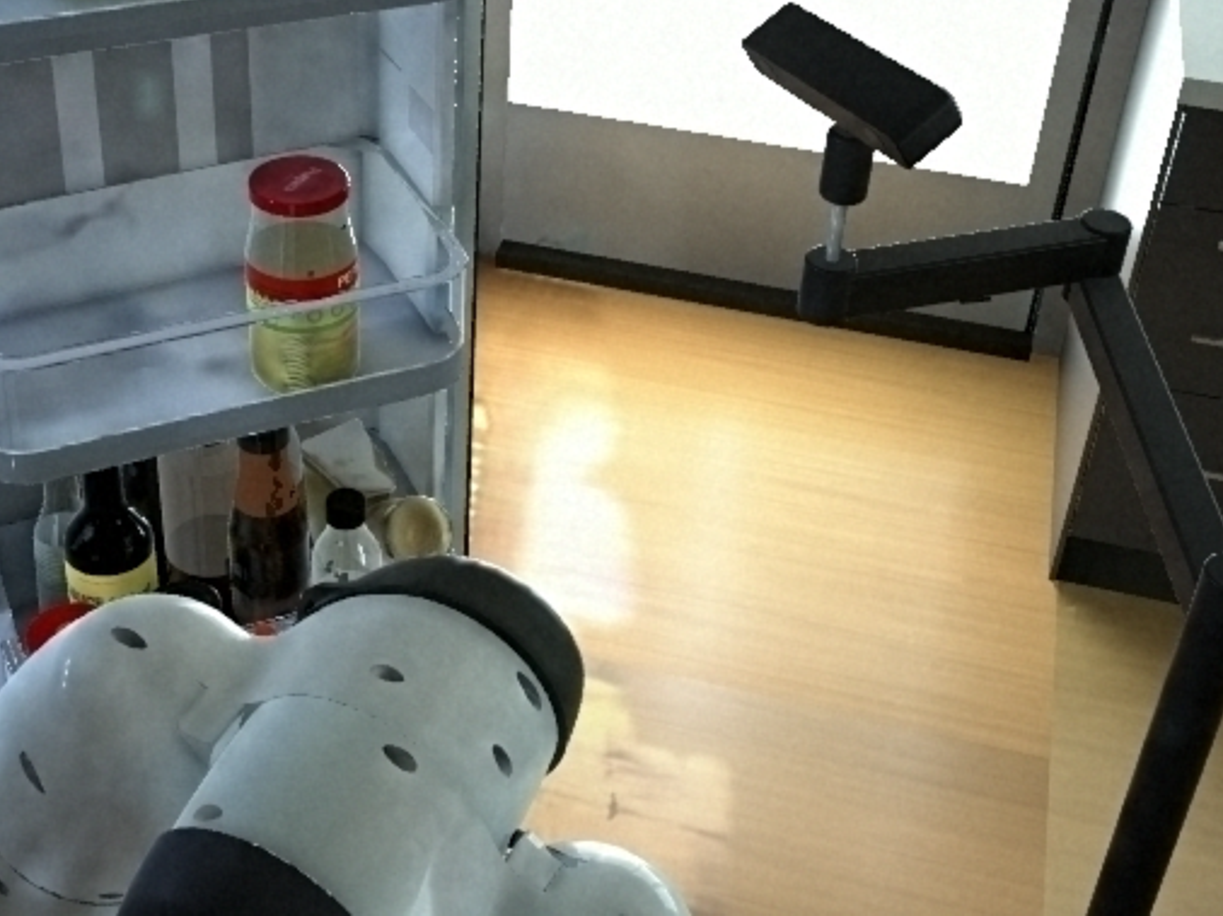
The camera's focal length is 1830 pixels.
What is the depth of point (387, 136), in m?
1.37
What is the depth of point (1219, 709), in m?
0.98
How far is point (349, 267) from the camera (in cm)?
121.2
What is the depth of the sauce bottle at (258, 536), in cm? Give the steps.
True size ≈ 5.9 cm
Edge pixels: (227, 538), (309, 534)
Size in the image = √((309 − 227)² + (538 − 534)²) = 82 px
Depth = focal length × true size / size in the image = 1830 × 5.9 / 82 = 131.7 cm
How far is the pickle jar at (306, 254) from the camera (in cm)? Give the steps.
True size ≈ 7.4 cm
Edge pixels: (244, 258), (357, 251)
Size in the image = √((357 − 244)² + (258 − 251)²) = 113 px
Depth = focal length × true size / size in the image = 1830 × 7.4 / 113 = 119.8 cm
